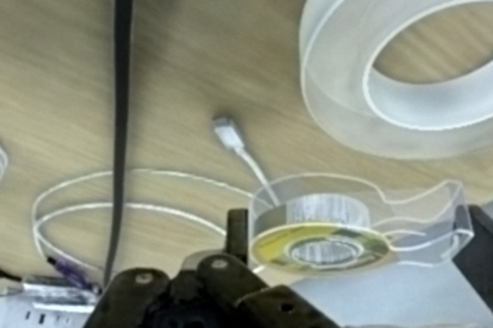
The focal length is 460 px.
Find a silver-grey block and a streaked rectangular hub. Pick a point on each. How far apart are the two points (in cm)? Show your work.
Silver-grey block: at (90, 296), depth ≈ 50.9 cm
Streaked rectangular hub: at (63, 285), depth ≈ 50.4 cm
Offset across the image ≈ 3.1 cm
Depth offset = 50.9 - 50.4 = 0.5 cm
Straight-line distance = √(offset across the image² + depth offset²) = √(3.1² + 0.5²) = 3.1 cm
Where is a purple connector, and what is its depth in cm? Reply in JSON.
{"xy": [76, 274], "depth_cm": 47.9}
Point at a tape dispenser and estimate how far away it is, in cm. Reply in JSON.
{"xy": [309, 209], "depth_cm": 15.7}
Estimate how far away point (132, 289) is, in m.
0.107
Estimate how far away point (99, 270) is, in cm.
47.6
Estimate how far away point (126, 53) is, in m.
0.211
